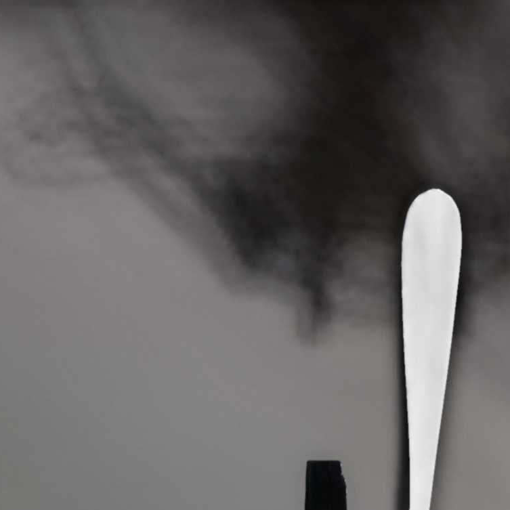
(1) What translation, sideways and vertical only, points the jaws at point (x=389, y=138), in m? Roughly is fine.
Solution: 0.01 left, 0.07 up
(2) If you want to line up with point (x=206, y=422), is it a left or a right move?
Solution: left
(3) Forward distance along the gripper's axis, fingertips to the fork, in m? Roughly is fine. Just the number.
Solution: 0.04
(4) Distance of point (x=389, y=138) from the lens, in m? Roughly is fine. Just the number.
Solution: 0.19
